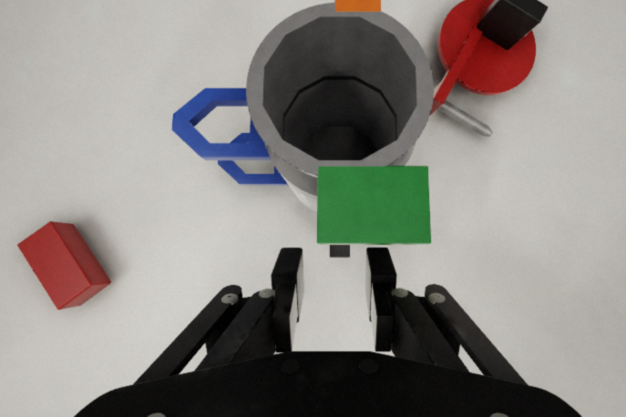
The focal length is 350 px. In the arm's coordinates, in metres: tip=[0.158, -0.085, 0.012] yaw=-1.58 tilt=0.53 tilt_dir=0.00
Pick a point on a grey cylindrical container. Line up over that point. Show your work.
Grey cylindrical container: pixel (350, 157)
Where the gripper would land: (336, 266)
Error right in the picture ≈ 0.007 m
Error up in the picture ≈ 0.058 m
Picture right, in the arm's axes = (cos(yaw), sin(yaw)) = (cos(-1.58), sin(-1.58)) = (-0.009, -1.000)
Picture up, in the arm's axes = (-sin(yaw), cos(yaw)) = (1.000, -0.009)
Move = error right * picture right + error up * picture up = 0.007 * (-0.009, -1.000) + 0.058 * (1.000, -0.009) = (0.058, -0.008) m
Goal = tip + move = (0.158, -0.085) + (0.058, -0.008) = (0.216, -0.093) m
Length of the move = sqrt(0.058^2 + (-0.008)^2) = 0.059 m
Lined up to begin with (within 0.02 m)? 0.059 >= 0.02, so no
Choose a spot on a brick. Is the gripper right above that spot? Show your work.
Brick: pixel (52, 251)
Where the gripper would land: (336, 266)
Error right in the picture ≈ -0.139 m
Error up in the picture ≈ 0.008 m
Picture right, in the arm's axes = (cos(yaw), sin(yaw)) = (cos(-1.58), sin(-1.58)) = (-0.009, -1.000)
Picture up, in the arm's axes = (-sin(yaw), cos(yaw)) = (1.000, -0.009)
Move = error right * picture right + error up * picture up = -0.139 * (-0.009, -1.000) + 0.008 * (1.000, -0.009) = (0.009, 0.139) m
Goal = tip + move = (0.158, -0.085) + (0.009, 0.139) = (0.167, 0.054) m
Length of the move = sqrt(0.009^2 + 0.139^2) = 0.139 m
Lined up (within 0.02 m)? 0.139 >= 0.02, so no
